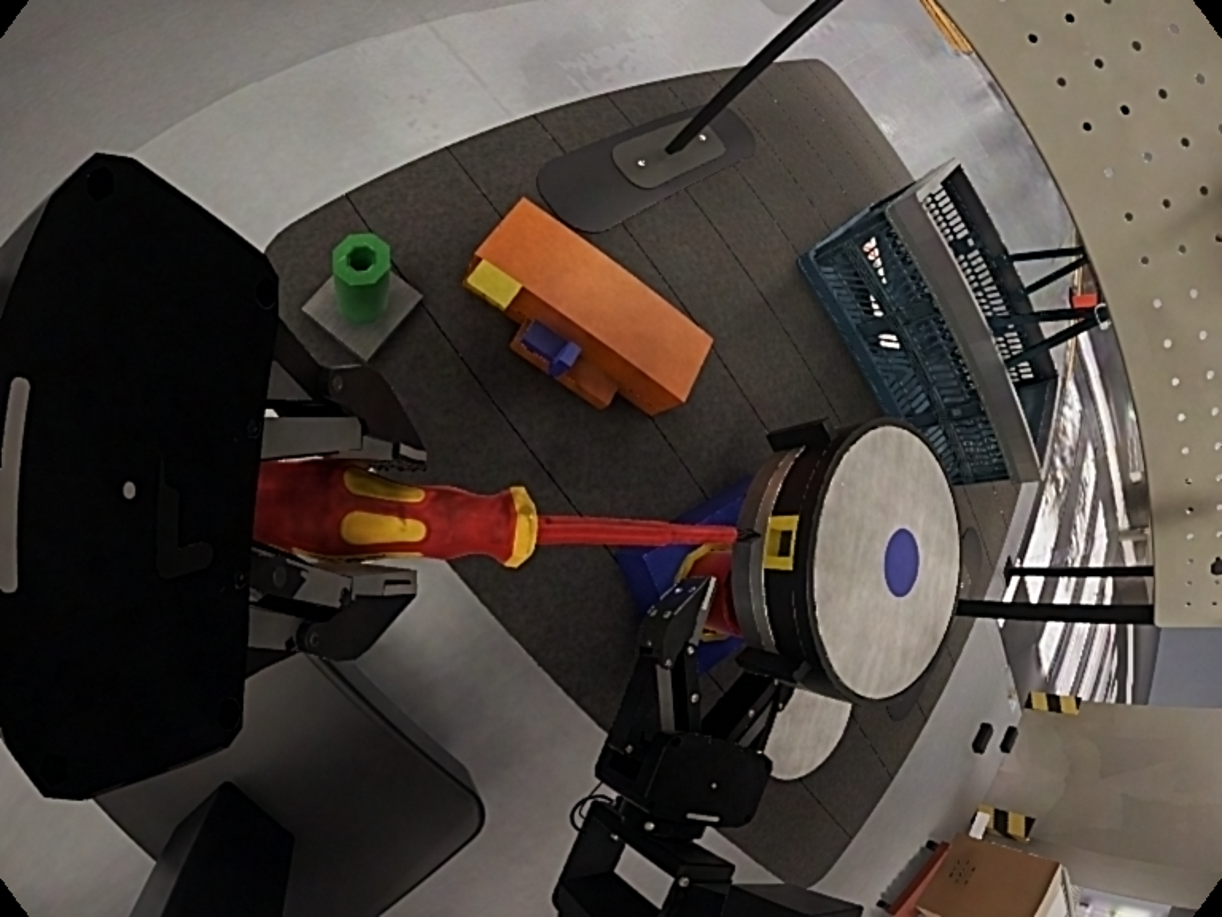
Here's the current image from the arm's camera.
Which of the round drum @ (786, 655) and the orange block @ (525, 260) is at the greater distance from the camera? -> the orange block
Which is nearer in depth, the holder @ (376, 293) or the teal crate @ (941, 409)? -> the holder
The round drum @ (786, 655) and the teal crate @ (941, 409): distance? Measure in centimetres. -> 34.5 centimetres
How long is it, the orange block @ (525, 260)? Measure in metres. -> 0.155 metres
